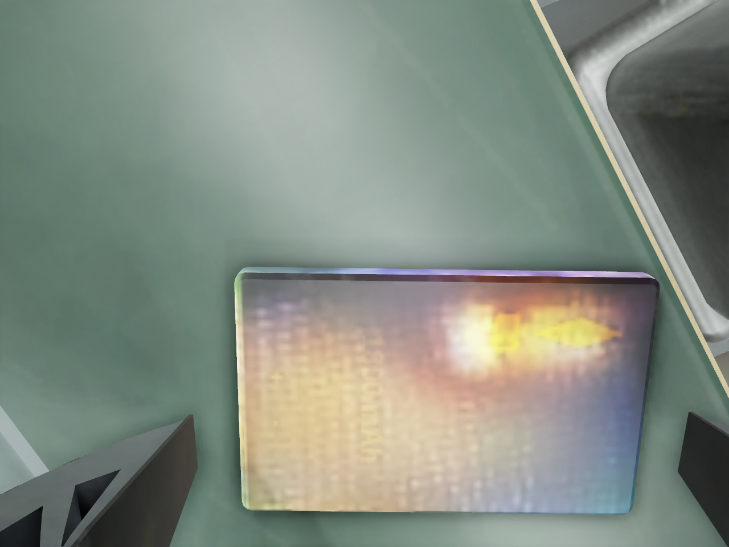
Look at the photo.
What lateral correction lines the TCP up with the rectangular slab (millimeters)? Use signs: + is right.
7
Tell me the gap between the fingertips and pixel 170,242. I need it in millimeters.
53
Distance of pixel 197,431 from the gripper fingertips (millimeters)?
45
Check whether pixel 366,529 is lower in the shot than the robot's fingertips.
yes
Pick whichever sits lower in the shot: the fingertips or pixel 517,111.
the fingertips
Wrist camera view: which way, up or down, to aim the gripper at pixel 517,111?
up
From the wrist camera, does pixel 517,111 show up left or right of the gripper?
right
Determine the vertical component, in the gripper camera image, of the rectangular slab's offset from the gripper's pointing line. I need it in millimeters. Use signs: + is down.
-8
